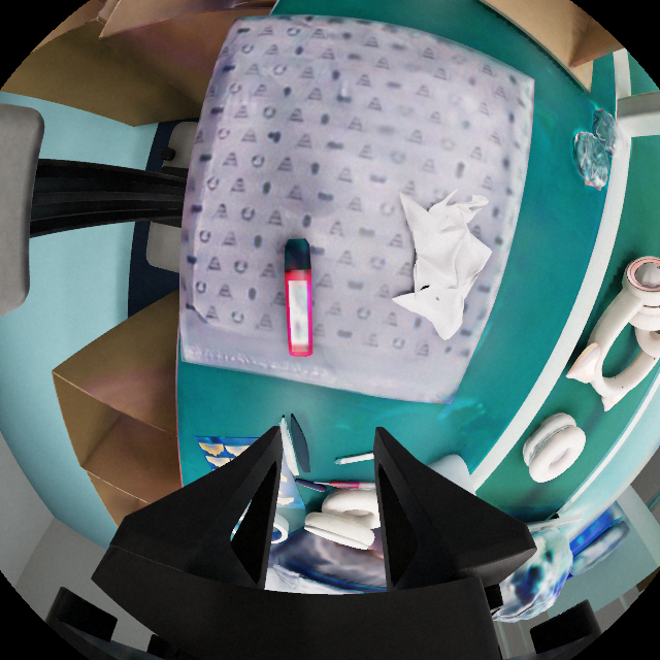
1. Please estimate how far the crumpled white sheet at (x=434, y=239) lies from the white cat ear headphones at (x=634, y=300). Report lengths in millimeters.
267 mm
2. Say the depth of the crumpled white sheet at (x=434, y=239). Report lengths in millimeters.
177 mm
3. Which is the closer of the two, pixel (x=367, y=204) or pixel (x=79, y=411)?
Pixel (x=367, y=204)
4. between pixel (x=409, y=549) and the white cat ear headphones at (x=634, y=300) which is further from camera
The white cat ear headphones at (x=634, y=300)
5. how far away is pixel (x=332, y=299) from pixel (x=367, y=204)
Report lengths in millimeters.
74 mm
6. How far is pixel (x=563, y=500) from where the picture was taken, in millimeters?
407 mm
